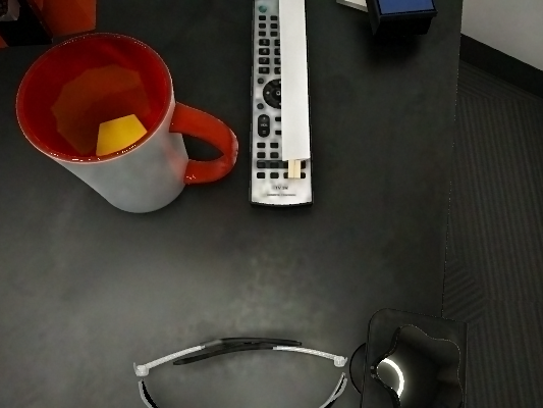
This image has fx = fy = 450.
Input: How far does the camera sit from the surface at column 510, row 57 in inches?
Output: 50.9
Input: Which is further into the scene, the surface at column 146, row 161 or the long white strip at column 294, row 117?
Output: long white strip at column 294, row 117
Input: closest to cam between the surface at column 116, row 386 and the surface at column 516, row 194?
Output: surface at column 116, row 386
Input: How far back from the lens is the glasses at column 139, row 371 in inches?
Output: 12.1
Input: Camera-to-surface at column 287, row 8 range in inches?
Output: 15.8
Input: How far does the camera sit from the surface at column 174, row 223 in inches?
Output: 14.1
Input: Please tell me the depth of the surface at column 85, row 244 as seen from the camera. (in inches)
Output: 13.8
